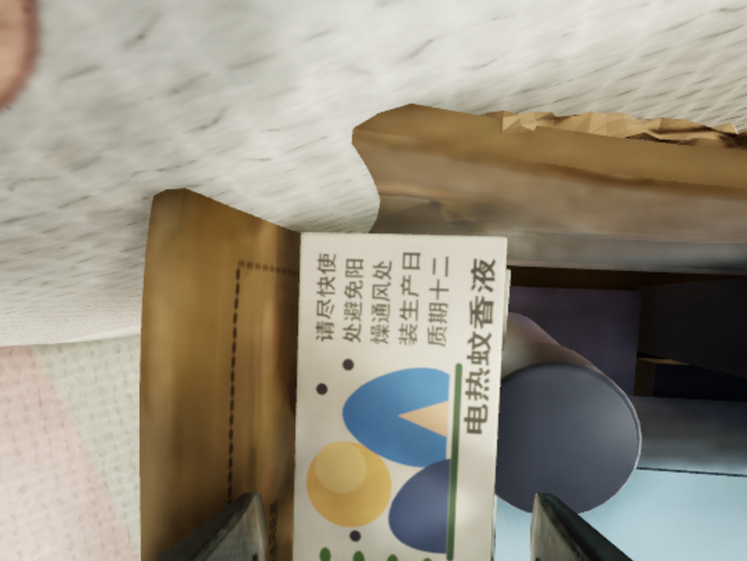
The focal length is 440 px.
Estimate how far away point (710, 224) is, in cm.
8.6
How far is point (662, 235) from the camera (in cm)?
10.3
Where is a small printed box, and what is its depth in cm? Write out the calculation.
Position in the image: (432, 388)
Endpoints: (295, 411), (498, 421)
Size in pixels = sqrt((498 - 295)^2 + (421 - 411)^2) = 203 px
Actual size ≈ 4.6 cm
Distance = focal length * actual size / size in pixels = 440 * 4.6 / 203 = 10.0 cm
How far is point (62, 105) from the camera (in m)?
0.055
